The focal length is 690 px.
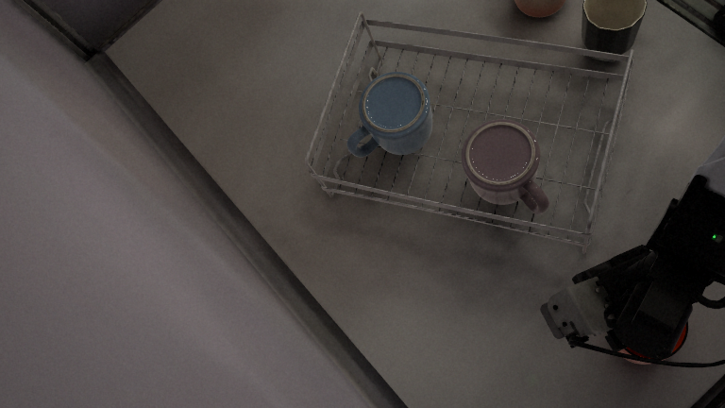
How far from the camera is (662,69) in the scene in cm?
105.0

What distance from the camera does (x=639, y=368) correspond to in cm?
92.7

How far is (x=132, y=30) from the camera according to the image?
131.0cm

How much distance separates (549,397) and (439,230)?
0.929 feet

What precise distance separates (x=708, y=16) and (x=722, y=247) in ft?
1.92

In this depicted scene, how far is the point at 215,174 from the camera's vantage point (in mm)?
1170

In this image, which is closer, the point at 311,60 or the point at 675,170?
the point at 675,170

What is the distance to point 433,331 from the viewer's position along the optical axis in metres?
1.00

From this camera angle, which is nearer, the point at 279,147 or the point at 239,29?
the point at 279,147

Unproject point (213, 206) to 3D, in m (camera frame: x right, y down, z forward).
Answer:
(-0.251, 0.004, 1.170)

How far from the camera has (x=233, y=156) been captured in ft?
3.85

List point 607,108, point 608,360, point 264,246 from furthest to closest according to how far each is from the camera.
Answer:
point 264,246 > point 607,108 > point 608,360

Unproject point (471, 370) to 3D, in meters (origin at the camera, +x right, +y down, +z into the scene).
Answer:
(0.154, 0.235, 0.975)

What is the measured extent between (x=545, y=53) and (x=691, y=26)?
21.9 centimetres

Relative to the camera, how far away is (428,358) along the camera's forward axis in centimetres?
99.4

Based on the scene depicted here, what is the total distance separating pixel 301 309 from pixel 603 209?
47.7 cm

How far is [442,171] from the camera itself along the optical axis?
107.9 centimetres
